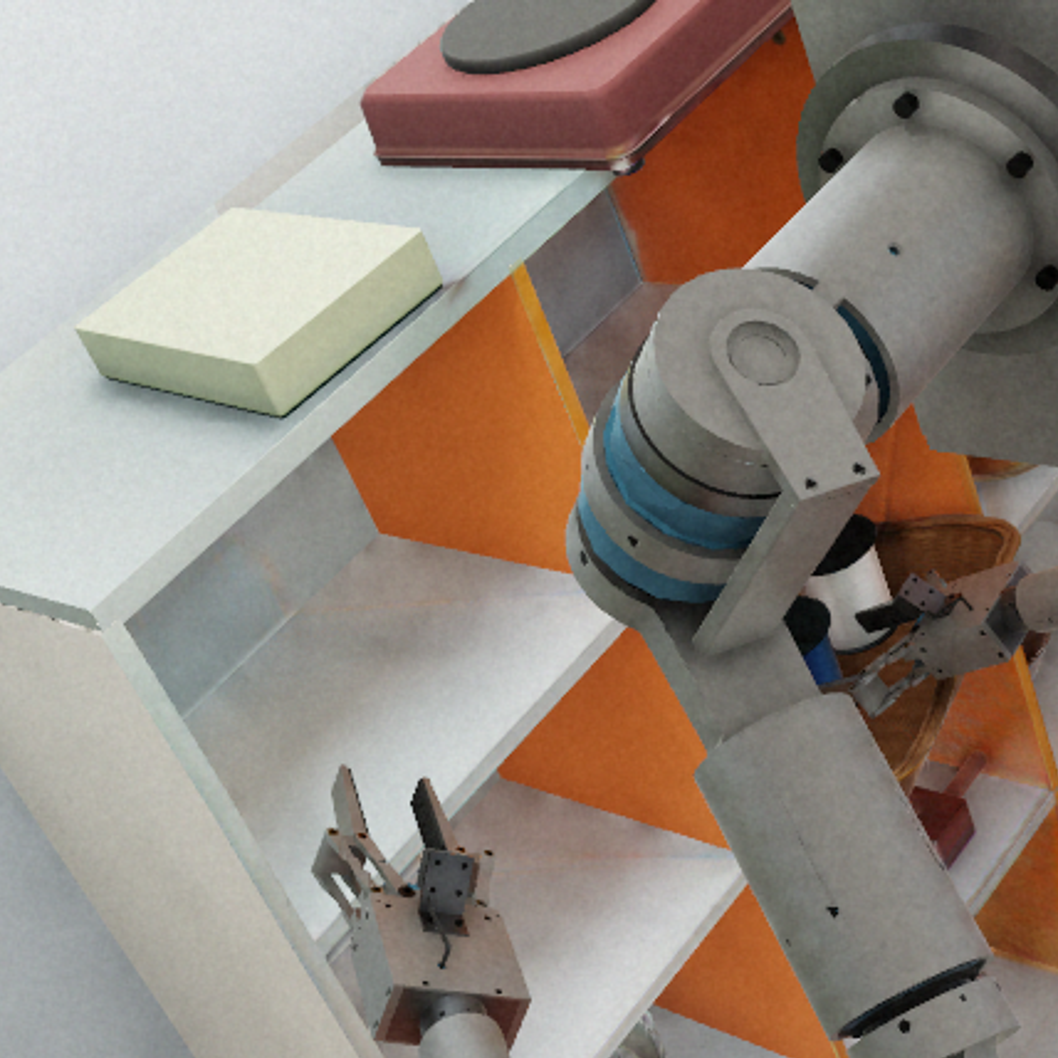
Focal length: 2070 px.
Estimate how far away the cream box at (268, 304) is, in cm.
142.3
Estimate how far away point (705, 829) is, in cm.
177.7
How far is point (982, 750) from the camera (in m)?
2.146
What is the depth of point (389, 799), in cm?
149.9
